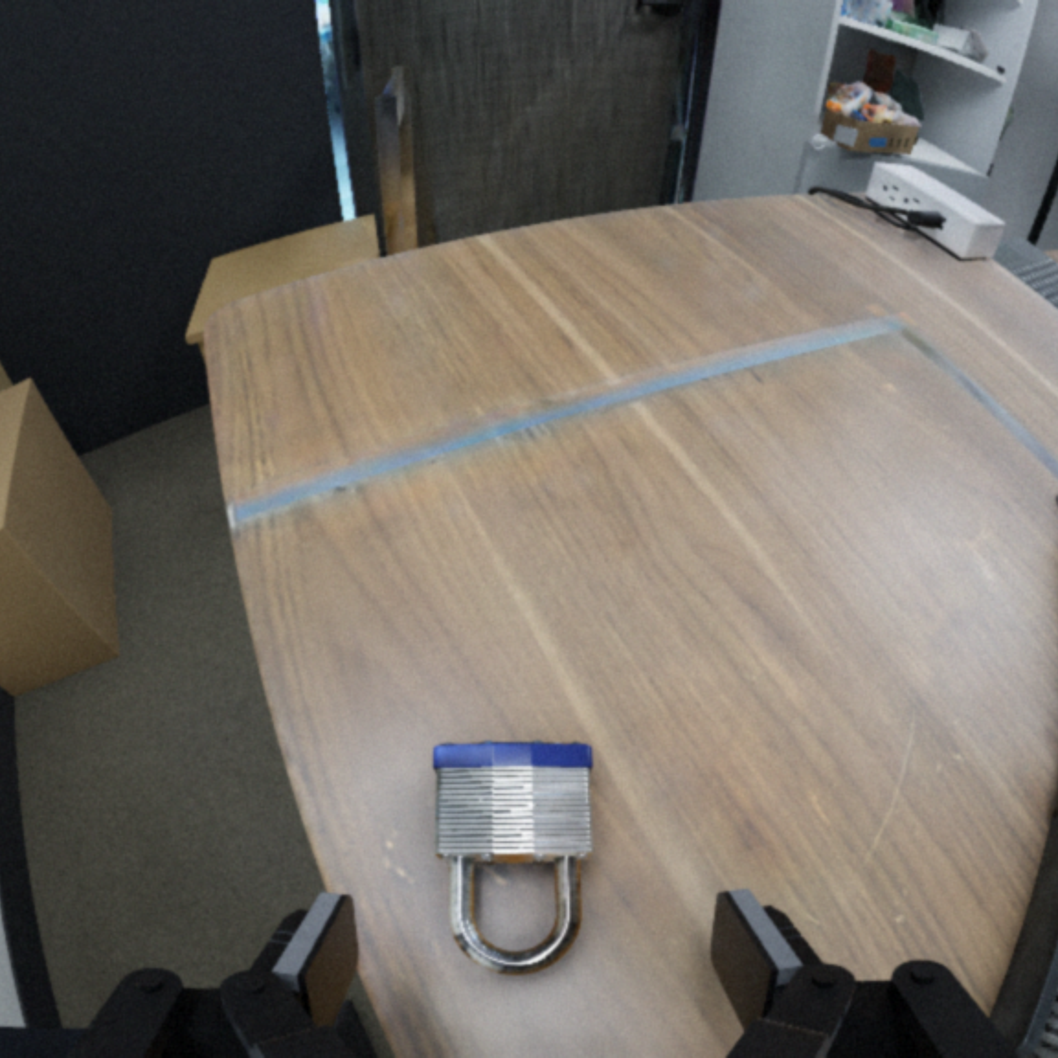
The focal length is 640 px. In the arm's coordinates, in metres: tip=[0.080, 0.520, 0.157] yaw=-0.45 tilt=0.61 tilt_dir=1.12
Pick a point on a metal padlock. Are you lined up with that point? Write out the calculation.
Metal padlock: pixel (500, 781)
Where the gripper would land if lowered straight down: (531, 930)
Error right in the image ≈ -0.009 m
Error up in the image ≈ 0.047 m
Image right, in the arm's axes = (cos(yaw), sin(yaw)) = (cos(-0.45), sin(-0.45)) = (0.900, -0.435)
Image up, in the arm's axes = (-sin(yaw), cos(yaw)) = (0.435, 0.900)
Move = error right × image right + error up × image up = -0.009 × (0.900, -0.435) + 0.047 × (0.435, 0.900) = (0.012, 0.046) m
Goal = tip + move = (0.080, 0.520) + (0.012, 0.046) = (0.092, 0.566) m
Distance to move = √(0.012² + 0.046²) = 0.048 m
Lined up (within 0.02 m)? 0.048 ≥ 0.02, so no
